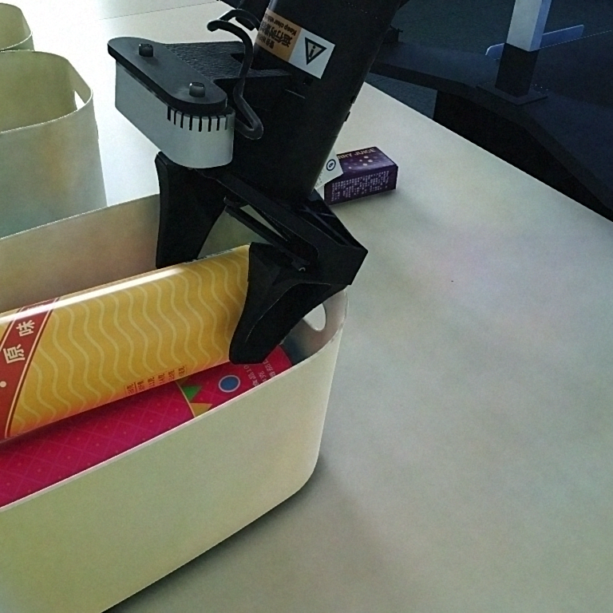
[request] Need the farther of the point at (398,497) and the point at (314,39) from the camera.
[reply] point at (398,497)
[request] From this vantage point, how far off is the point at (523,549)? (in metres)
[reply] 0.374
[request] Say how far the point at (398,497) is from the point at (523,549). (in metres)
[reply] 0.080
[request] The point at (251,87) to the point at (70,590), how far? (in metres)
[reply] 0.253
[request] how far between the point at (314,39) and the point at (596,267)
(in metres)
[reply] 0.428
